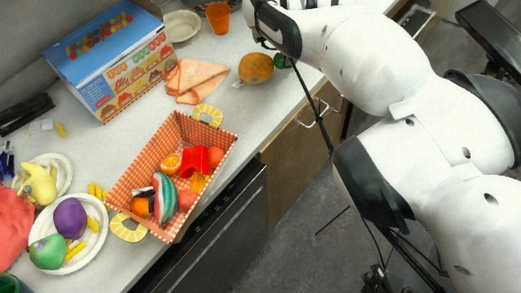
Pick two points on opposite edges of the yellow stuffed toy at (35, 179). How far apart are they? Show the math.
Physical span: about 9.0 cm
Opposite edges: (35, 202), (36, 164)
Span in pixels = sqrt((36 - 35)^2 + (202 - 164)^2) = 38 px
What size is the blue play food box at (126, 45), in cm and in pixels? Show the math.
Physical span: about 30.5 cm
Opposite edges: (71, 91), (163, 15)
Span in pixels = sqrt((163 - 71)^2 + (91 - 15)^2) = 119 px
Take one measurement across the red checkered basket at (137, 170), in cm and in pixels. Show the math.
Physical span: about 33.0 cm
Opposite edges: (125, 241), (223, 115)
Span in pixels = sqrt((223 - 125)^2 + (241 - 115)^2) = 160 px
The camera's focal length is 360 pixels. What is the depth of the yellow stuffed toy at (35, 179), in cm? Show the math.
Depth = focal length * physical span / span in pixels = 360 * 9.0 / 38 = 85.3 cm
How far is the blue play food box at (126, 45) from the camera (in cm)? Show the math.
Depth = focal length * physical span / span in pixels = 360 * 30.5 / 119 = 92.3 cm
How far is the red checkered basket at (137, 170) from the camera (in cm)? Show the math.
Depth = focal length * physical span / span in pixels = 360 * 33.0 / 160 = 74.2 cm
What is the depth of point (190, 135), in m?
0.90
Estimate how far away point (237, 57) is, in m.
1.09
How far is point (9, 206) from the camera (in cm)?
84.1
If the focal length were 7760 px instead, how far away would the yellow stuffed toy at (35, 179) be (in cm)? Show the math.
Depth = focal length * physical span / span in pixels = 7760 * 9.0 / 38 = 1837.9 cm
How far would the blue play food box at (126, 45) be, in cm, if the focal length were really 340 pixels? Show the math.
Depth = focal length * physical span / span in pixels = 340 * 30.5 / 119 = 87.1 cm
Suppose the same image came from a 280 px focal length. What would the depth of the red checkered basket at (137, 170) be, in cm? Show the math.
Depth = focal length * physical span / span in pixels = 280 * 33.0 / 160 = 57.8 cm
